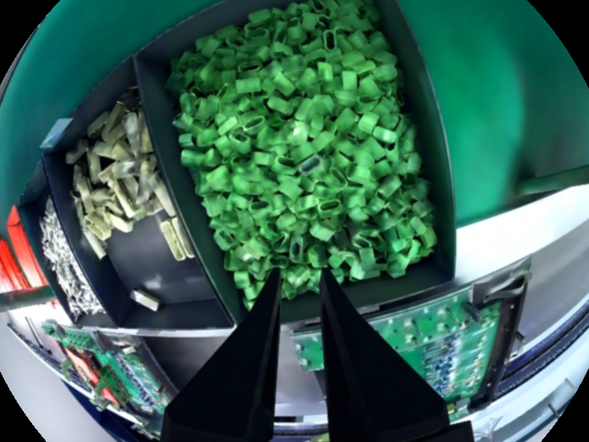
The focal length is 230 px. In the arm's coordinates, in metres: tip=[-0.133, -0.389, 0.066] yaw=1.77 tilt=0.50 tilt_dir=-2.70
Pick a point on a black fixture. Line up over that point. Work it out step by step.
Black fixture: at (511, 279)
Spot straight below the gripper: (308, 245)
Gap right in the picture: about 0.222 m
Gap up in the picture: about -0.044 m
Picture right, in the arm's axes = (cos(yaw), sin(yaw)) = (cos(1.77), sin(1.77)) = (-0.198, 0.980)
Picture up, in the arm's axes = (-sin(yaw), cos(yaw)) = (-0.980, -0.198)
Move = gap right * picture right + gap up * picture up = 0.222 * (-0.198, 0.980) + (-0.044) * (-0.980, -0.198) = (-0.001, 0.226) m
New position = tip + move = (-0.133, -0.389) + (-0.001, 0.226) = (-0.134, -0.163) m
Distance to move = sqrt((-0.001)^2 + 0.226^2) = 0.226 m
Already lined up (within 0.02 m)? 0.226 >= 0.02, so no
